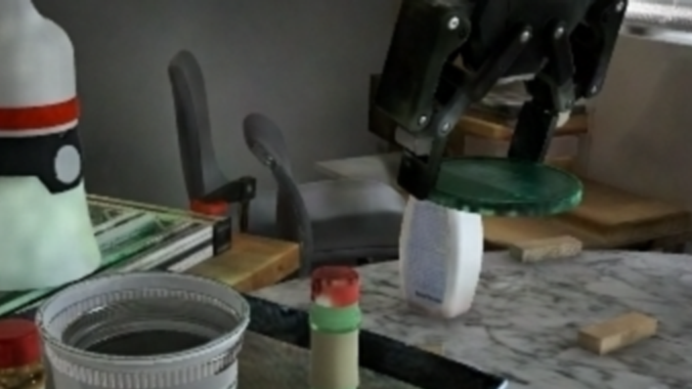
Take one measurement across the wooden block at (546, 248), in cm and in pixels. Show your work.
Real size ≈ 8.0 cm
Edges: (509, 254), (580, 244)
Apparent size = √((580 - 509)² + (254 - 244)²) = 72 px
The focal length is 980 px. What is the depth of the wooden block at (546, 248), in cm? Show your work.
Depth = focal length · real size / apparent size = 980 · 8.0 / 72 = 108.9 cm
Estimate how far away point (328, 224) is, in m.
2.160
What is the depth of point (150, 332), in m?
0.587
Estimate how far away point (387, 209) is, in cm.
223.5
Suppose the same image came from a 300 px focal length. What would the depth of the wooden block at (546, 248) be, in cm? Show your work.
Depth = focal length · real size / apparent size = 300 · 8.0 / 72 = 33.3 cm
